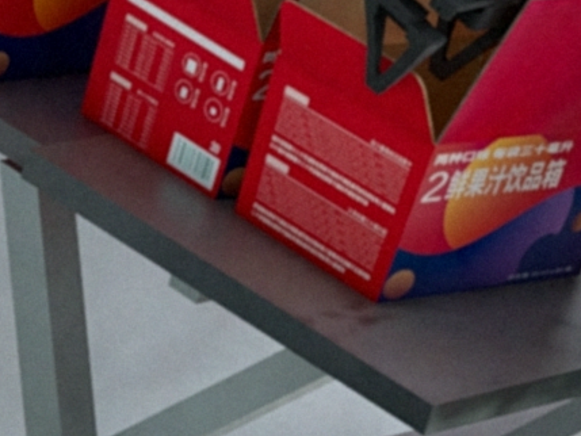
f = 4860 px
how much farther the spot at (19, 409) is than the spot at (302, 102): 0.91 metres.
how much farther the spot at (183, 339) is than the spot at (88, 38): 0.83 metres.
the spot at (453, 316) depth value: 3.52 metres.
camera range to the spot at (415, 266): 3.51 metres.
